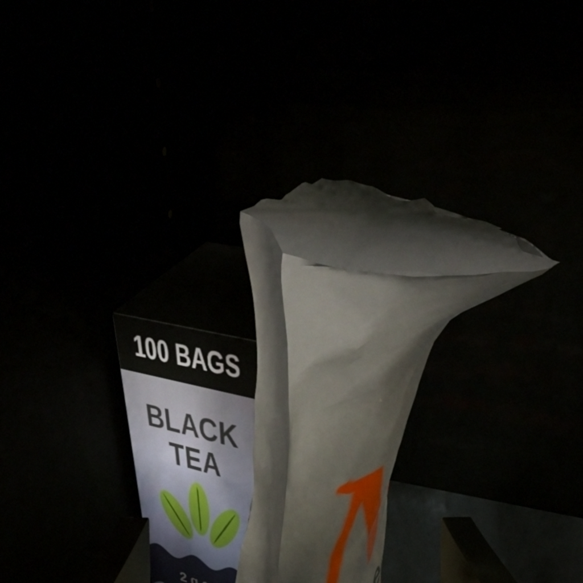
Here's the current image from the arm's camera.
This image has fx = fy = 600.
**In this picture, how far from the camera is the spot at [501, 422] (centimeters)? Round it. Leave out the unit.**
36

**distance left right from fingers to the spot at [173, 196] (centimeters)? Round it.**
6 left

**Measure the sideways offset of the spot at [501, 422] from the jaws. Answer in centimeters. Round it.**
12 right

**Across and up/down, how far is the spot at [62, 431] from where the TCP is pointing (centimeters)? Round it.**
9 left, 0 up

**The spot at [62, 431]: still ahead of the fingertips after they advance 20 cm in the direction they face?**
No

**Tell me the up/down offset of the spot at [173, 196] relative to the end effector's line of sight in the wrist image. Answer in centimeters. Round it.**
10 up

